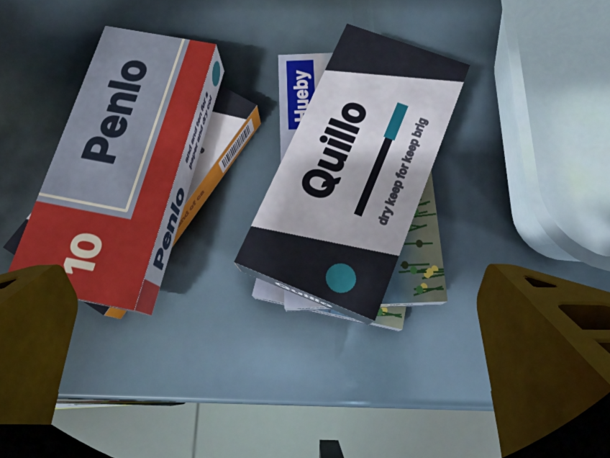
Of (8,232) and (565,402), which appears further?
(8,232)

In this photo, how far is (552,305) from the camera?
0.265 feet

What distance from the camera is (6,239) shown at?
0.28m

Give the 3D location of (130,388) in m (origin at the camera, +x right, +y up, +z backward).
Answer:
(-0.099, -0.090, -0.253)

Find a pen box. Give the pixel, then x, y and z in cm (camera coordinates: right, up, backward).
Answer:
(221, 147), at (-5.0, 4.9, -27.1)

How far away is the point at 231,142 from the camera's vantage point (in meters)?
0.28

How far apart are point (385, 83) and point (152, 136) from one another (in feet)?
0.43

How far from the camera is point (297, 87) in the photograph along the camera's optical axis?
0.27 meters

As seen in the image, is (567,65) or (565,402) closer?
(565,402)

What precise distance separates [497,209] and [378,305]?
0.394 ft

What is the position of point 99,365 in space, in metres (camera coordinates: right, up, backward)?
(-0.118, -0.078, -0.257)

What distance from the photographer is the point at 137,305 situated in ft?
0.73

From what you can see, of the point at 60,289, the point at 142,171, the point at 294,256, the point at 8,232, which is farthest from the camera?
the point at 8,232

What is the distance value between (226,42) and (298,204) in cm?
16.0

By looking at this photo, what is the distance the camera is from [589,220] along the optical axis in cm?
27.4

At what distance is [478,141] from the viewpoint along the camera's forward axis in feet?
0.96

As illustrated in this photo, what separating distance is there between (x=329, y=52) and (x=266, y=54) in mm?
44

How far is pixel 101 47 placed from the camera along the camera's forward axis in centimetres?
26.4
